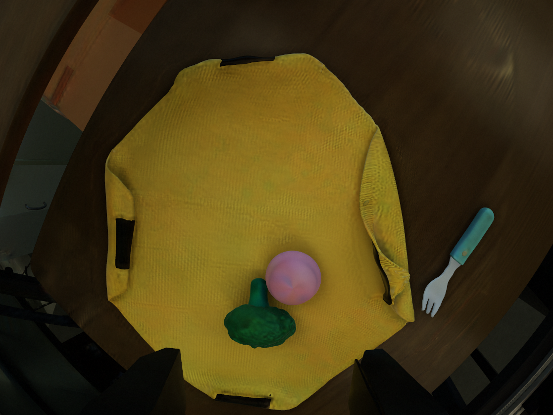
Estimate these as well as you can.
Which of the green toy broccoli near (x=244, y=325) and the surface at (x=364, y=326) is at the greater distance from the camera? -> The surface at (x=364, y=326)
depth of the pink ball near (x=282, y=279)
No need to be exact. -> ~0.21 m
Tell me how far into the scene the surface at (x=187, y=117) sits, measured from the camera. No need to be exact. -> ~0.24 m
